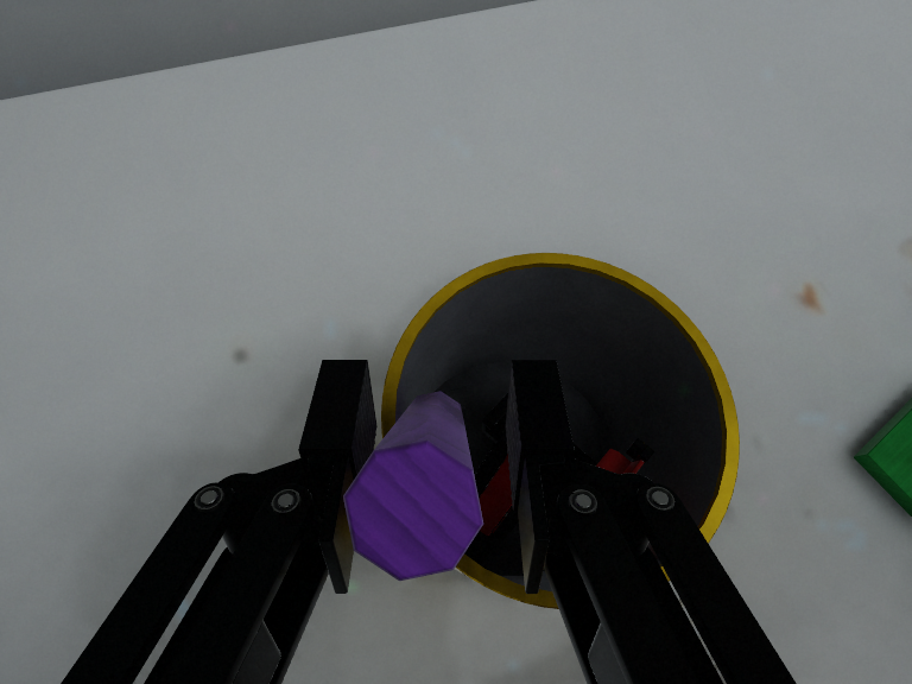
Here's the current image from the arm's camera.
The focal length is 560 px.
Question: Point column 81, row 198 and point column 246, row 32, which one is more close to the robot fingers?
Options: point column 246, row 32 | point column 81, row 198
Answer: point column 81, row 198

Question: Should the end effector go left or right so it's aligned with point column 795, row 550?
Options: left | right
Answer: right

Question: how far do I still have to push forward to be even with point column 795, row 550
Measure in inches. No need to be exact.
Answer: 1 inch.

